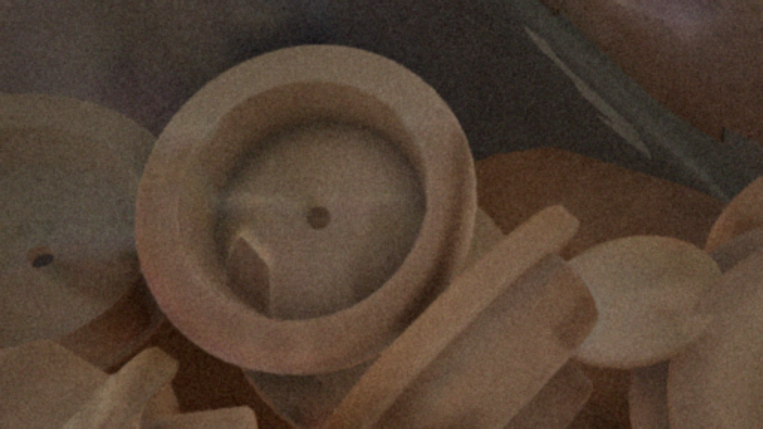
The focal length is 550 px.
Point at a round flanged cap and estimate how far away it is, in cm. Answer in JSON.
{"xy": [295, 169], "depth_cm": 14.9}
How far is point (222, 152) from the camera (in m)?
0.14
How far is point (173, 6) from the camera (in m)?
0.15
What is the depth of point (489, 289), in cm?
9.6
